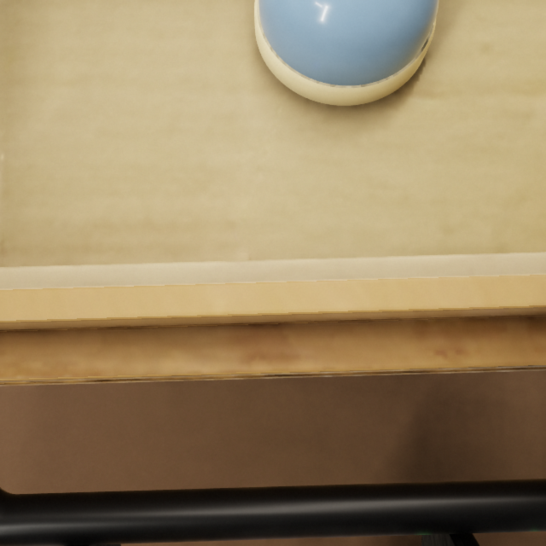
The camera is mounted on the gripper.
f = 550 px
Nearer to camera: the surface at <491, 159>, or the surface at <268, 468>? The surface at <491, 159>.
Camera-to-surface at <103, 407> range? Measure in inches. 15.4 inches.
Need depth of the surface at <112, 155> from the camera. Measure in inches. 7.9 inches.
Let me check the distance from the surface at <491, 159> to the surface at <234, 189>. Measure in inches. 3.7 inches.
